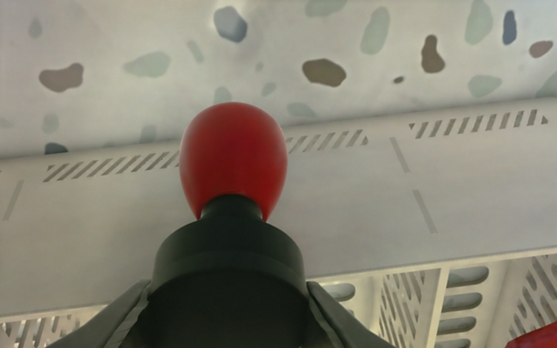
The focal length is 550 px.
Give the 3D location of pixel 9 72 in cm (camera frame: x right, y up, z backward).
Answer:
(-10.9, 4.1, -22.2)

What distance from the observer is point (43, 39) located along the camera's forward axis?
0.704ft

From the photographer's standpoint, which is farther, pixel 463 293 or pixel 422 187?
pixel 463 293

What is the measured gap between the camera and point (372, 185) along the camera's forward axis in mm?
215

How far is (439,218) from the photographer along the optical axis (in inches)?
7.84

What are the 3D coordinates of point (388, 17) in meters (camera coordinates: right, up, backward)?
(0.045, 0.064, -0.224)

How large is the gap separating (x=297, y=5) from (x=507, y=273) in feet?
0.68

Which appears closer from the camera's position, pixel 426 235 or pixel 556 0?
pixel 426 235

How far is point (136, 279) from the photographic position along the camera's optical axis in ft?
0.61

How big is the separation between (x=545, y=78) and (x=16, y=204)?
0.24 metres

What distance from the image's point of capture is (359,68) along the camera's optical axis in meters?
0.24

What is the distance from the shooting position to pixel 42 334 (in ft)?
0.77

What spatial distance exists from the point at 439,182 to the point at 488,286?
0.15 meters

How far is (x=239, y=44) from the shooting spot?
224 millimetres

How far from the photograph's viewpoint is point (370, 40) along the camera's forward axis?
0.23 meters

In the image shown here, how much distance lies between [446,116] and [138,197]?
14.1 cm

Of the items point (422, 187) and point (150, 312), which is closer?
point (150, 312)
